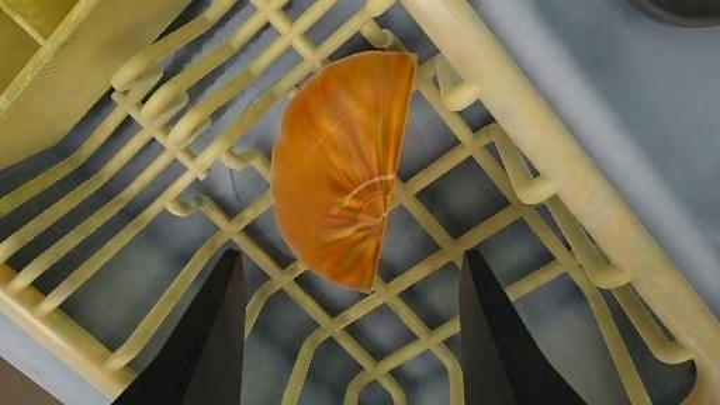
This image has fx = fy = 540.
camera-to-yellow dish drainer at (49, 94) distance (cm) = 12.1
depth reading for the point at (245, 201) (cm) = 18.2
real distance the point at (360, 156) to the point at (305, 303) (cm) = 8.8
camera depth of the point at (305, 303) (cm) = 18.7
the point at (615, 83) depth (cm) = 14.9
